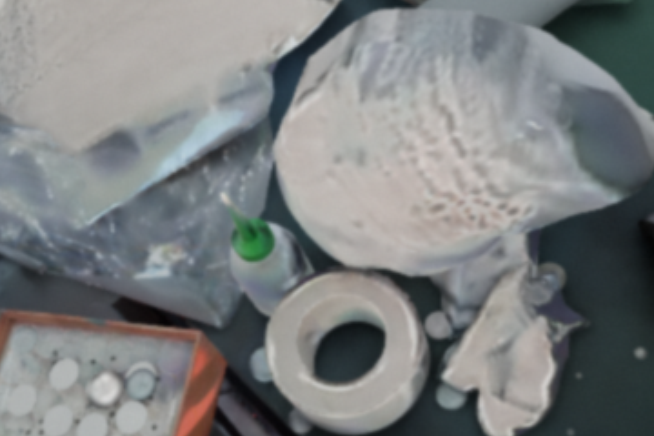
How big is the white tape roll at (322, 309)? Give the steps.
True size ≈ 13.8 cm
Edge pixels: (315, 272), (378, 430)
Size in pixels = sqrt((378 - 315)^2 + (430 - 272)^2) = 170 px
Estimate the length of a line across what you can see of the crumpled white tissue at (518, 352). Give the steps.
True size ≈ 12.1 cm
Edge pixels: (476, 411), (562, 294)
Size in pixels = sqrt((562 - 476)^2 + (411 - 294)^2) = 145 px
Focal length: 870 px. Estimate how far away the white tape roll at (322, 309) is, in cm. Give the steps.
Depth = focal length * true size / size in pixels = 870 * 13.8 / 170 = 70.6 cm
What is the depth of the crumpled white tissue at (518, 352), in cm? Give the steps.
Depth = focal length * true size / size in pixels = 870 * 12.1 / 145 = 72.6 cm
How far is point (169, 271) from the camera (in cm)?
81.9
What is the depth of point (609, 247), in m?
0.736
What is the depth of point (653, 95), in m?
0.791
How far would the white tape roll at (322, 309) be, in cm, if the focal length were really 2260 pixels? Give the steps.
Depth = focal length * true size / size in pixels = 2260 * 13.8 / 170 = 183.5 cm
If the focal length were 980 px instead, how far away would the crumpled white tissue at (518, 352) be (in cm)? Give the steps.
Depth = focal length * true size / size in pixels = 980 * 12.1 / 145 = 81.8 cm
